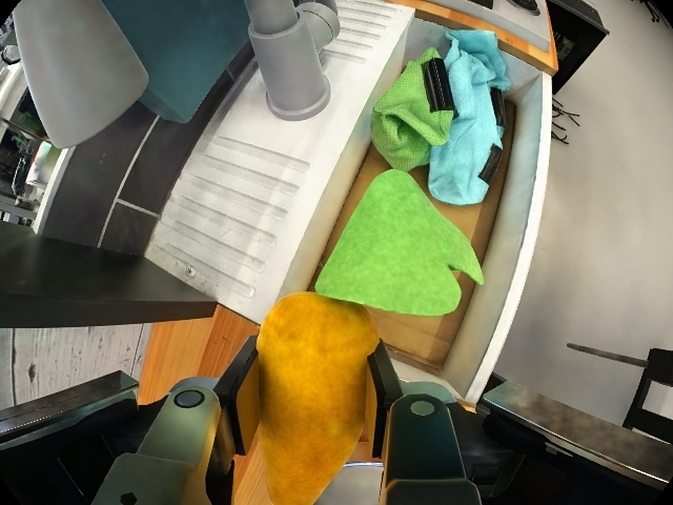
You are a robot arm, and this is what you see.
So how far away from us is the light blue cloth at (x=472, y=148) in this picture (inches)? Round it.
About 10in.

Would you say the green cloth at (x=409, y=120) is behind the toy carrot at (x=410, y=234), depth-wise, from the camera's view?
Yes.

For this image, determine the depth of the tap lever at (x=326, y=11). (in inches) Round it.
About 5in.

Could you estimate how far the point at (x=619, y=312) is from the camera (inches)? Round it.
About 25in.

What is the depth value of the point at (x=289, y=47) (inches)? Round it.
About 5in.

